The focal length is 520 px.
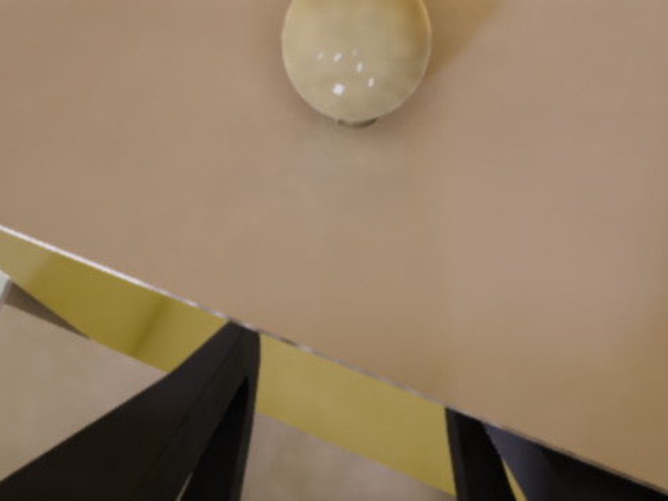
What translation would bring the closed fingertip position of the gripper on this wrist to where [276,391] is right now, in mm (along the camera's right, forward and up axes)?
(-29, 113, -44)

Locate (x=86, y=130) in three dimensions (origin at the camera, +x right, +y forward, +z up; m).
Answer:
(-0.038, 0.079, 0.018)

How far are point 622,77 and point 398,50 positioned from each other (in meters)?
0.041

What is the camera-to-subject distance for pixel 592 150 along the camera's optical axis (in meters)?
0.073

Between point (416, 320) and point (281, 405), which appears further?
point (281, 405)

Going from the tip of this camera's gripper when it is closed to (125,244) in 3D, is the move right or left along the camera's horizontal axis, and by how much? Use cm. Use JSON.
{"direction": "left", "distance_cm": 3.1}

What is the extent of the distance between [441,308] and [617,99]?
0.044 metres

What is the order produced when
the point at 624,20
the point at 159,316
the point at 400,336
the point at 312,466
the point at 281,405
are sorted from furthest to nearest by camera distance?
the point at 159,316
the point at 281,405
the point at 312,466
the point at 624,20
the point at 400,336

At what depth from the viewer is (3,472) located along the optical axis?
0.130 m

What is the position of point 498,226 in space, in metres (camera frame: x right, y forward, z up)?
(0.021, 0.067, 0.003)

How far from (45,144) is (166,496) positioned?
54mm

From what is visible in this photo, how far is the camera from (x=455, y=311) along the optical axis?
2.44 inches

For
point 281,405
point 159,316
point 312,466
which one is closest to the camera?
point 312,466

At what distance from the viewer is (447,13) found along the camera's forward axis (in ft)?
0.289

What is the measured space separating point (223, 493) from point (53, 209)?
5.8 cm

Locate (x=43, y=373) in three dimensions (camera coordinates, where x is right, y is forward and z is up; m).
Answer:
(-0.082, 0.146, -0.035)

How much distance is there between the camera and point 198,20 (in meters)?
0.090

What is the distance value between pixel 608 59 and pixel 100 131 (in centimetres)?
7.9

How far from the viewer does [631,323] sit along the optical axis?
0.060 m

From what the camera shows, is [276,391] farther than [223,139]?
Yes

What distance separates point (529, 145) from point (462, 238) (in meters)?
0.019

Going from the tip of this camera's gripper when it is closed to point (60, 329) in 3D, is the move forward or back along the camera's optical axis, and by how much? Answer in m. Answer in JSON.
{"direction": "forward", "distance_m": 0.037}

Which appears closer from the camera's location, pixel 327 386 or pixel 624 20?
pixel 624 20

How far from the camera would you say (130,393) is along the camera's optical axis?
0.140 metres

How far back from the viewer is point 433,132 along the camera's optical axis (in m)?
0.076

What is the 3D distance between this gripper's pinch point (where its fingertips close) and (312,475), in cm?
3.8

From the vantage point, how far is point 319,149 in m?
0.075
